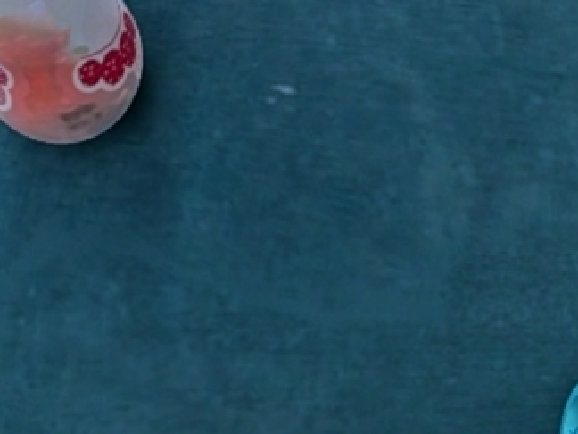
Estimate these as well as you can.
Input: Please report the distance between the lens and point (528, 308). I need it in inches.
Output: 10.8
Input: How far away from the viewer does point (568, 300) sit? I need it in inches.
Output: 10.8
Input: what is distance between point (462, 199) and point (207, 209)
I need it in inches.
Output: 4.1
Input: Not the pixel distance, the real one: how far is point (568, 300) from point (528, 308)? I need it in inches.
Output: 0.7
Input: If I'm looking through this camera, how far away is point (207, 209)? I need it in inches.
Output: 11.2
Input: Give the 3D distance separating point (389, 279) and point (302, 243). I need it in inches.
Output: 1.5
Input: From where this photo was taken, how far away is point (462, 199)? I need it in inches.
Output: 11.2
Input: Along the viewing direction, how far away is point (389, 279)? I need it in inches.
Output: 10.9
